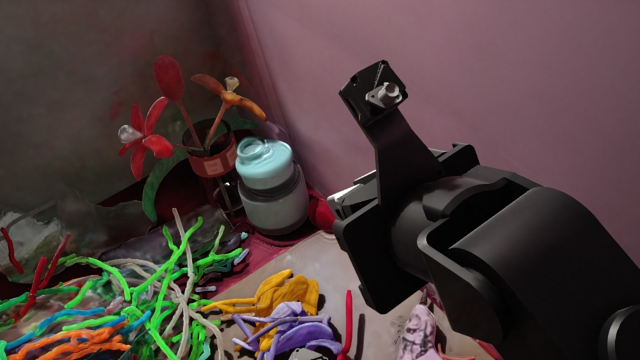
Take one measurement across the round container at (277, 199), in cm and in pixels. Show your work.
True span ≈ 7.8 cm
Endpoints: (245, 209), (307, 191)
Span in pixels = √((307 - 245)² + (209 - 191)²) = 65 px
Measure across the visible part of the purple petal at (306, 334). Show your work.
True span ≈ 5.3 cm
Endpoints: (278, 342), (329, 328)
Span in pixels = √((329 - 278)² + (342 - 328)²) = 53 px
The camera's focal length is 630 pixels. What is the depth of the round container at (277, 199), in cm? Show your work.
Depth = focal length × true span / span in pixels = 630 × 7.8 / 65 = 75.6 cm
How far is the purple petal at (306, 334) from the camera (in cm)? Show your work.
Depth = focal length × true span / span in pixels = 630 × 5.3 / 53 = 63.0 cm
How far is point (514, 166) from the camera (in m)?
0.43
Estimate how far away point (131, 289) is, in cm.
67.3
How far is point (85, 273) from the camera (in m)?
0.78
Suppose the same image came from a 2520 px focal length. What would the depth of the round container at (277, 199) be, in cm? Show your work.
Depth = focal length × true span / span in pixels = 2520 × 7.8 / 65 = 302.4 cm
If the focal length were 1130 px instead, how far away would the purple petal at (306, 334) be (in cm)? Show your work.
Depth = focal length × true span / span in pixels = 1130 × 5.3 / 53 = 113.0 cm
